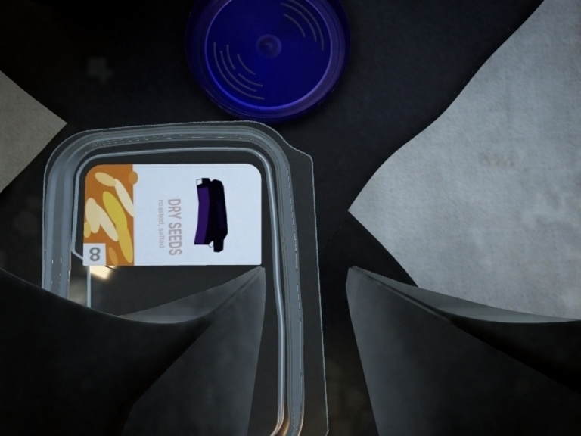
**Question:** How far from the camera would you say pixel [161, 221] is? Tell me briefly.
**Answer:** Roughly 152 millimetres from the viewpoint.

**Question:** Who's closer to the camera, pixel [506, 367] or pixel [287, 27]? Tell me briefly.
**Answer:** Closer: pixel [506, 367]

**Question:** Looking at this photo, what's the depth of pixel [86, 251]? Tell me briefly.
**Answer:** Somewhere near 150 millimetres.

**Question:** Tell me if pixel [492, 119] is nearer to the camera than 240 millimetres.
**Answer:** yes

